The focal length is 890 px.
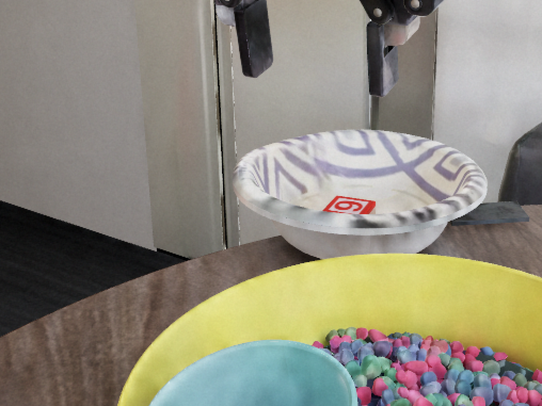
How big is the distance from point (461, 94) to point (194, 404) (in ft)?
5.851

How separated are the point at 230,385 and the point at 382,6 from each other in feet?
0.615

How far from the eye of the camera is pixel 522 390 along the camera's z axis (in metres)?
0.310

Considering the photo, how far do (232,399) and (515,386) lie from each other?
0.108 metres

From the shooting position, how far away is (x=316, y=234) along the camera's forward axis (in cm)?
48.9

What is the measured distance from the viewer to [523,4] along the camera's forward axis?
5.939 ft

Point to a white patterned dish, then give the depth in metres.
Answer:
[441,184], 0.549 metres

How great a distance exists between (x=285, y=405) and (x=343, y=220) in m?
0.194

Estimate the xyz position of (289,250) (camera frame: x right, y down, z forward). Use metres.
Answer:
(0.011, 0.028, 0.527)

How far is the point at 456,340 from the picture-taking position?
34.9cm

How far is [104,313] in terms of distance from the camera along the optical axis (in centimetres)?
47.2

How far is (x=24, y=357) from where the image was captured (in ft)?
1.442

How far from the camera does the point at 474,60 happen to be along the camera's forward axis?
192.3 cm

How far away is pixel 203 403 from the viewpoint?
0.903 feet

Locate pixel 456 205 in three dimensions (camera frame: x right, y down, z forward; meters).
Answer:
(0.099, 0.001, 0.473)
